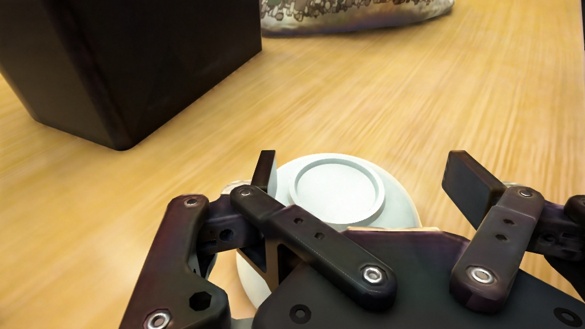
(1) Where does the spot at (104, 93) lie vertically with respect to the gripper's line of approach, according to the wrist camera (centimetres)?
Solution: Up by 0.4 centimeters
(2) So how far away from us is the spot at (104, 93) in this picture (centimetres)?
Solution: 26.8 centimeters
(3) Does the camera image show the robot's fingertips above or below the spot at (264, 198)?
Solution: Above
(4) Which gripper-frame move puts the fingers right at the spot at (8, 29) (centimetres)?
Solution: Left by 26.7 centimeters, then up by 5.3 centimeters, then forward by 11.6 centimeters
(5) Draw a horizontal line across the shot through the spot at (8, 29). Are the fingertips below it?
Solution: Yes
